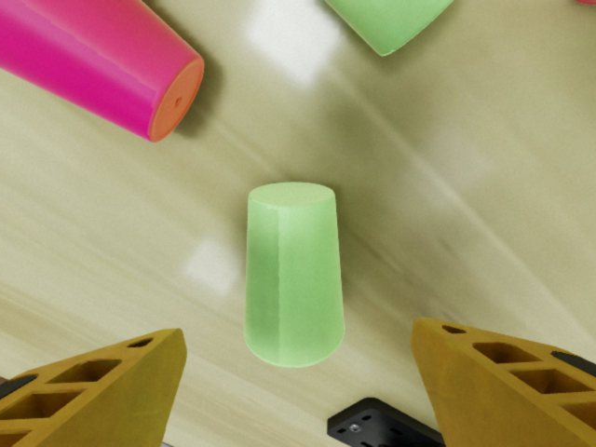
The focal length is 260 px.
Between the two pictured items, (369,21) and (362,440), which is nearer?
(369,21)

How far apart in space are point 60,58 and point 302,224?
98mm

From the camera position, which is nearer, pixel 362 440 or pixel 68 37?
pixel 68 37

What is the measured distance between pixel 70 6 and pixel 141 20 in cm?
1.9

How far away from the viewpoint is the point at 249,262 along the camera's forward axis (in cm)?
13.1

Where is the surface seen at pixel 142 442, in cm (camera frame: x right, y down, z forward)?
(-4.0, 5.7, 7.0)

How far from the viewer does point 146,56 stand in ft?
0.303

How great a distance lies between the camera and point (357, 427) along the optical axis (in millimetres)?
243

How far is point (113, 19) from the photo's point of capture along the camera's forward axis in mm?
88

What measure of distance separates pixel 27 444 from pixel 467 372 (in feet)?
0.288

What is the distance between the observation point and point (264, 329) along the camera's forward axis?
13.2 centimetres

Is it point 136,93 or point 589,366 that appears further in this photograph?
point 136,93

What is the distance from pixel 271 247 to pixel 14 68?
0.356 ft

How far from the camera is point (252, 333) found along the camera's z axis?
0.456 ft

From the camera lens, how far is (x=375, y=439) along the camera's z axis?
0.839 ft

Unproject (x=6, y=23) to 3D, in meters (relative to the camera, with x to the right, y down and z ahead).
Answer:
(-0.087, -0.060, 0.082)

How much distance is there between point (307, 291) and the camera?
0.122m

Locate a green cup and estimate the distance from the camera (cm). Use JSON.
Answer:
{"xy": [305, 275], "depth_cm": 12.0}
